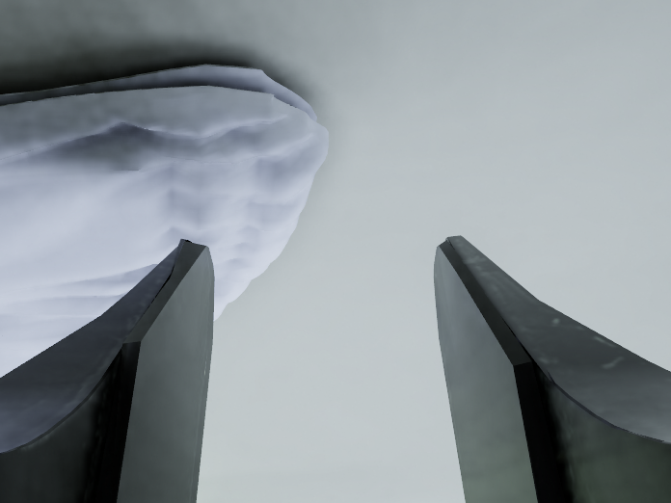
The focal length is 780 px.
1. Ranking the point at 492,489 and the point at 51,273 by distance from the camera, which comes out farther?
The point at 51,273
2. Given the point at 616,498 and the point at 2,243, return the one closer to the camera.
The point at 616,498
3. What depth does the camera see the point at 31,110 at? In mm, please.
Approximately 140 millimetres
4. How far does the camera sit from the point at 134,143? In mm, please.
Approximately 146 millimetres
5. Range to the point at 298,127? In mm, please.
Approximately 151 millimetres
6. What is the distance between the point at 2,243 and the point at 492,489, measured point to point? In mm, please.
Approximately 111 millimetres
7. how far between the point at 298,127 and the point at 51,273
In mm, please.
Approximately 66 millimetres
